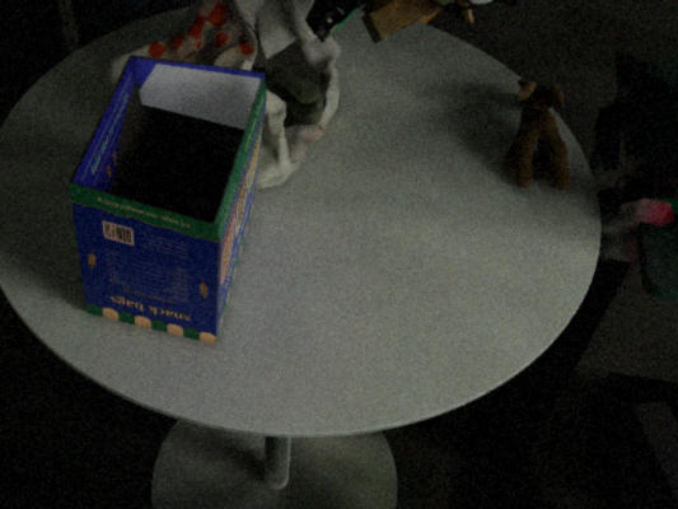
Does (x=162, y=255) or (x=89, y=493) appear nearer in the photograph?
(x=162, y=255)

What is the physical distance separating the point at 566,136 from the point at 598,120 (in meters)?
0.130

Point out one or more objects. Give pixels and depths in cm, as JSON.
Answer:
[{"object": "blue box", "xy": [179, 191], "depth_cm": 114.7}, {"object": "brown plush toy", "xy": [555, 155], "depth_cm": 118.4}]

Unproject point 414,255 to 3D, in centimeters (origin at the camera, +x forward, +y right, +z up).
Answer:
(110.6, 10.4, -0.1)

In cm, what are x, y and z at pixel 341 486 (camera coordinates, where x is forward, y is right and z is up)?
(201.4, 0.7, -58.5)

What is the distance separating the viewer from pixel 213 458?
2.039 meters

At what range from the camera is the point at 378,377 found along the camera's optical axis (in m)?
0.971

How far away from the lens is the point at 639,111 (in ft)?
4.285

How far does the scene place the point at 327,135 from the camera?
1.256m

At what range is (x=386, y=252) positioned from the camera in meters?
1.105

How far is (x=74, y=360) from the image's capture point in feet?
3.136

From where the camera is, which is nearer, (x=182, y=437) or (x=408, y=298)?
(x=408, y=298)

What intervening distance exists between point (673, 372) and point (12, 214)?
6.327 feet

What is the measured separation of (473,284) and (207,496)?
116.6cm

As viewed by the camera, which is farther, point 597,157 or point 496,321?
point 597,157

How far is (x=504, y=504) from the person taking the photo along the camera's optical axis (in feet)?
6.214

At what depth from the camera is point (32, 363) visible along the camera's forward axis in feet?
7.200

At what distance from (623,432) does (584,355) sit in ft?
1.424
